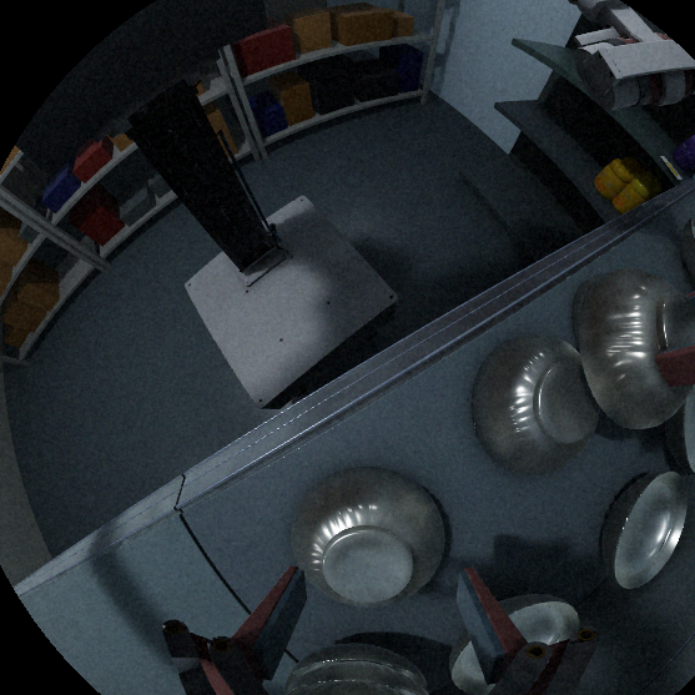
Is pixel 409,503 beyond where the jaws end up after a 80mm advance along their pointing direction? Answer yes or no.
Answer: No.
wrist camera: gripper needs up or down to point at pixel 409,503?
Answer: Up.
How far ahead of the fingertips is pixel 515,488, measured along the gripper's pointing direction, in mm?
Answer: 87mm.
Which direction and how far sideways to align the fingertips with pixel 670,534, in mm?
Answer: Right by 292mm.
